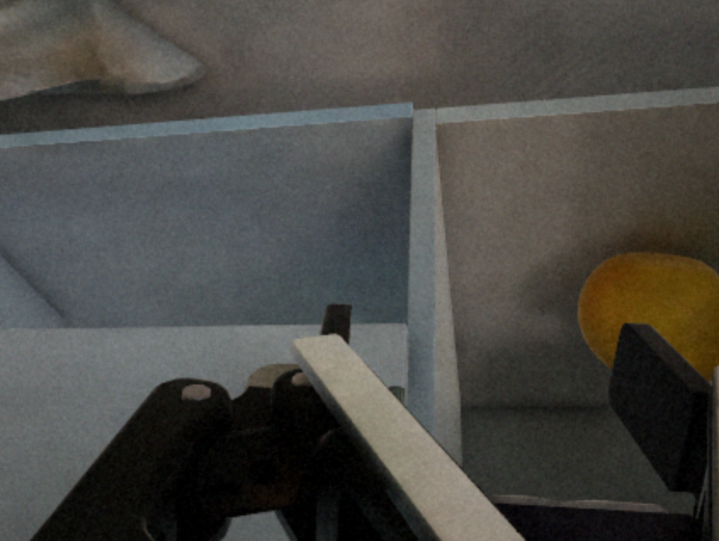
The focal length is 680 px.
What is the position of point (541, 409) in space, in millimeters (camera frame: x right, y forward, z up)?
(128, 486, -97)

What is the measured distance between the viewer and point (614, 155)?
28.1cm

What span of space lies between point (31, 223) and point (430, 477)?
0.325 m

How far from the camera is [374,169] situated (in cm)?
30.2

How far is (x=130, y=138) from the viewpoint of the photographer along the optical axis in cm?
29.5

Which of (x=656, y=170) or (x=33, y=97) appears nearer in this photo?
(x=656, y=170)

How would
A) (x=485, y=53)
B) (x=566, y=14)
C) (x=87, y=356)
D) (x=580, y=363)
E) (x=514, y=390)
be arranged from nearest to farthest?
(x=87, y=356) → (x=566, y=14) → (x=485, y=53) → (x=580, y=363) → (x=514, y=390)

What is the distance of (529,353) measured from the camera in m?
0.423

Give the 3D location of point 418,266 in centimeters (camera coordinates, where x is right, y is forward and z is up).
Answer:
(2.0, 23.4, 0.1)

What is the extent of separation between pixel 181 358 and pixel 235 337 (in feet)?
0.059

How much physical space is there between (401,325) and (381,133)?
0.342ft

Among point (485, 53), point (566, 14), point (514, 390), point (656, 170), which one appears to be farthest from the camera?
point (514, 390)

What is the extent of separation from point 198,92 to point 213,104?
0.036ft

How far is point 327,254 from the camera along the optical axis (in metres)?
0.357

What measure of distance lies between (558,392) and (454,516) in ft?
1.344

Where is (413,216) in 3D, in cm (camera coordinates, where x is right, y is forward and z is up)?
(2.0, 24.7, 1.9)

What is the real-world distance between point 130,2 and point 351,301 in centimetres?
19.4

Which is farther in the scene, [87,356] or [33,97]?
[33,97]

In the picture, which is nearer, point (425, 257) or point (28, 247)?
point (425, 257)

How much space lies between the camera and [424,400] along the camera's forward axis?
0.206 meters

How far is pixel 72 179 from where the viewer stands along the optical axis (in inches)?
12.61

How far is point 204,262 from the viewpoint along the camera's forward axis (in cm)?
37.1

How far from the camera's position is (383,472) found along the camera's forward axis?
8.7cm
